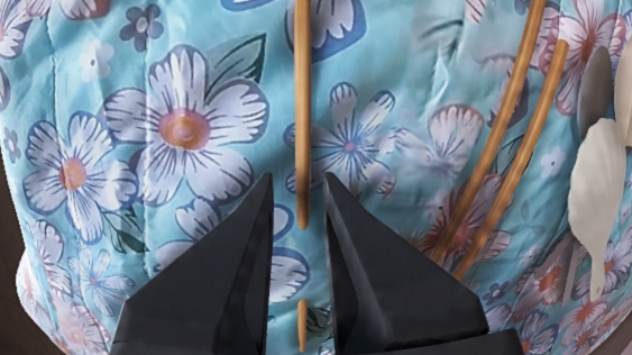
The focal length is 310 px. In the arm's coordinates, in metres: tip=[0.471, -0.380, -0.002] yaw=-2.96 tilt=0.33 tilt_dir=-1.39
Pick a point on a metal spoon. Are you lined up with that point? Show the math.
Metal spoon: at (596, 109)
Going straight down, the gripper lands at: (297, 178)
Error right in the picture ≈ 0.163 m
Error up in the picture ≈ 0.038 m
Picture right, in the arm's axes = (cos(yaw), sin(yaw)) = (cos(-2.96), sin(-2.96)) = (-0.984, -0.181)
Picture up, in the arm's axes = (-sin(yaw), cos(yaw)) = (0.181, -0.984)
Move = error right × picture right + error up × picture up = 0.163 × (-0.984, -0.181) + 0.038 × (0.181, -0.984) = (-0.154, -0.067) m
Goal = tip + move = (0.471, -0.380) + (-0.154, -0.067) = (0.317, -0.447) m
Distance to move = √((-0.154)² + (-0.067)²) = 0.168 m
Lined up (within 0.02 m)? 0.168 ≥ 0.02, so no
